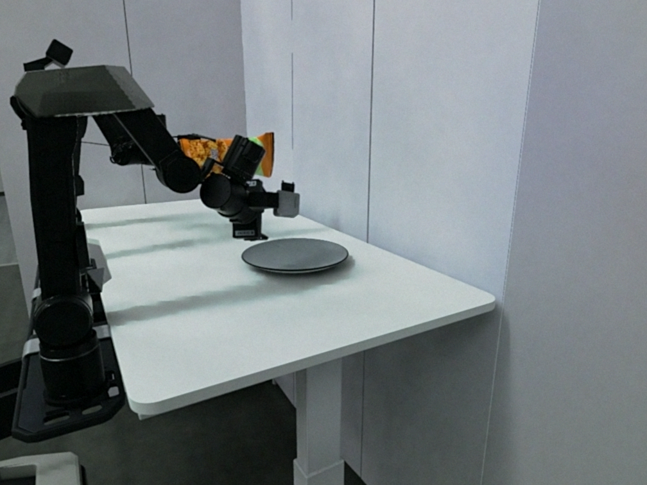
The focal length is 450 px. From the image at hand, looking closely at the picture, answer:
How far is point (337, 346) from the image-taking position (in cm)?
60.9

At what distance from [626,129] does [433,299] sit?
376 millimetres

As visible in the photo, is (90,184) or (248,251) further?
(90,184)

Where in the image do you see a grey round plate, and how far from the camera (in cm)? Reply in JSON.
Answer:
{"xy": [287, 252], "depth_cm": 100.2}

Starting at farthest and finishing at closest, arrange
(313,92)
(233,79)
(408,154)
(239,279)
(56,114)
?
(233,79) > (313,92) > (408,154) > (239,279) > (56,114)

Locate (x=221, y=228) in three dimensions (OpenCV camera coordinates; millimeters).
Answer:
(-284, -40, 1237)

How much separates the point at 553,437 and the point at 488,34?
2.310 ft

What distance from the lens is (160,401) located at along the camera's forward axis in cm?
49.3

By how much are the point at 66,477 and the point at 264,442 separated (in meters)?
0.619

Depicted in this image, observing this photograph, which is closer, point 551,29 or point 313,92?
point 551,29

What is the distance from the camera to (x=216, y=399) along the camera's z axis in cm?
172.4

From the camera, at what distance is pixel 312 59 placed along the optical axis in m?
1.239

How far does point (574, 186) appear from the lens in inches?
26.96

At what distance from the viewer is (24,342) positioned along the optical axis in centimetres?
215.1

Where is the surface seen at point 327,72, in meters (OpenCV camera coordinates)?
(0.009, -0.451, 1.183)

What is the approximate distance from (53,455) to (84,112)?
3.126 feet

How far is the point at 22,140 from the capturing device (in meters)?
1.366

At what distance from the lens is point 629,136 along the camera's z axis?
2.077ft
